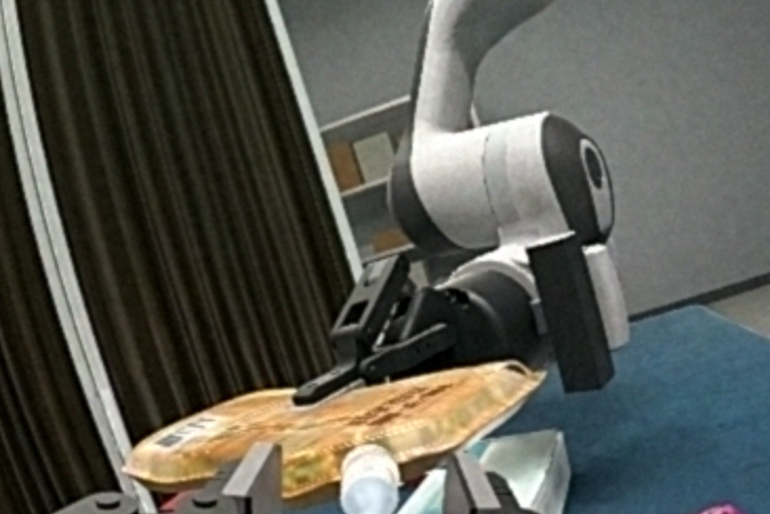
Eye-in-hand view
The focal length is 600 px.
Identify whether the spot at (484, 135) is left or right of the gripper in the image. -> Right.
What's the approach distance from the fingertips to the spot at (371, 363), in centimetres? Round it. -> ~14cm.
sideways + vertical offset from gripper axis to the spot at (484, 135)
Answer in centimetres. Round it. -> Right by 8cm, up by 14cm.
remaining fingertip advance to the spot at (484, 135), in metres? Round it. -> ~0.31m.
